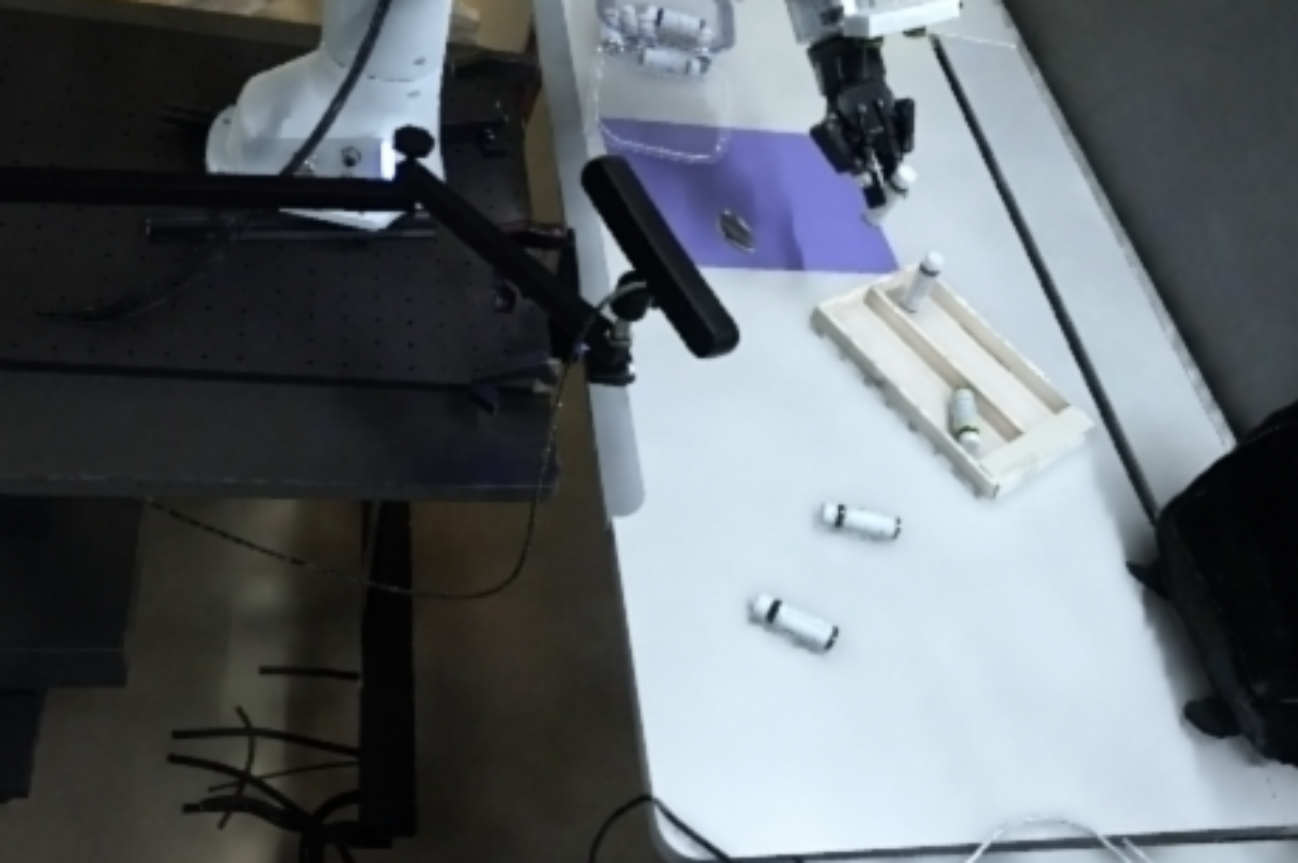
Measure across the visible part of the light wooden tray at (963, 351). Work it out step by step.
True span ≈ 29.5 cm
Edges: (863, 285), (1046, 468)
Span in pixels = √((1046 - 863)² + (468 - 285)²) = 259 px
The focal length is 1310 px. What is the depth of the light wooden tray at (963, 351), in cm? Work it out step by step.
Depth = focal length · true span / span in pixels = 1310 · 29.5 / 259 = 149.2 cm
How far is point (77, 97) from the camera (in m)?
1.309
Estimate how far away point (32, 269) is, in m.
1.153
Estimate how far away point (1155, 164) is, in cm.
171.5
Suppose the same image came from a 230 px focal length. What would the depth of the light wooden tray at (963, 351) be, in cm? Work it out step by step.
Depth = focal length · true span / span in pixels = 230 · 29.5 / 259 = 26.2 cm
